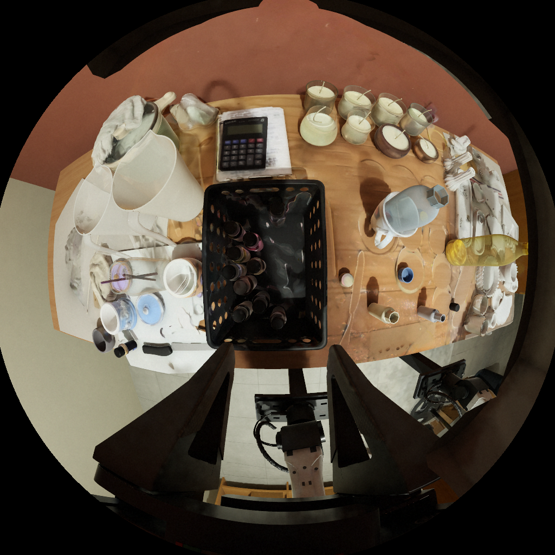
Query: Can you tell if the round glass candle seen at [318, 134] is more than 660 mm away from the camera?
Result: No
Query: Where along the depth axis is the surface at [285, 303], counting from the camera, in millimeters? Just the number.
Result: 385
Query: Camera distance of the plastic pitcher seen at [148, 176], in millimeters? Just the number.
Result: 280
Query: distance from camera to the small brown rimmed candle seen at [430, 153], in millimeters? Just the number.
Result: 326
